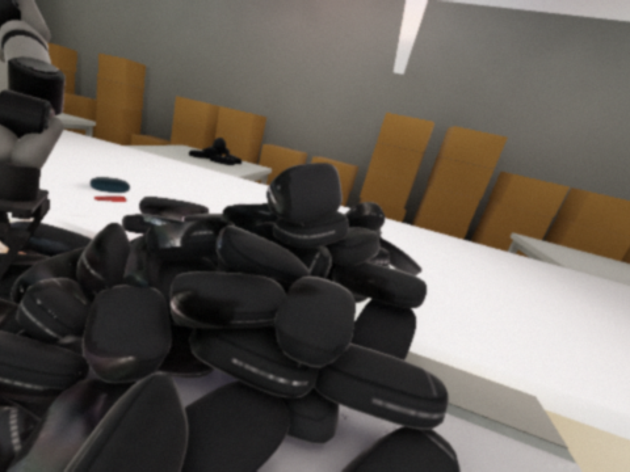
<question>What's the depth of the spot at pixel (437,447) in this frame? (in m) Digits only.</question>
<answer>0.333</answer>
<question>Distance from camera: which is greater, the spot at pixel (146,430) or the spot at pixel (0,327)?</question>
<answer>spot at pixel (0,327)</answer>
<question>Is distance camera to the black pouch at (252,256) smaller than 0.8 metres? (yes/no)</question>
<answer>yes</answer>
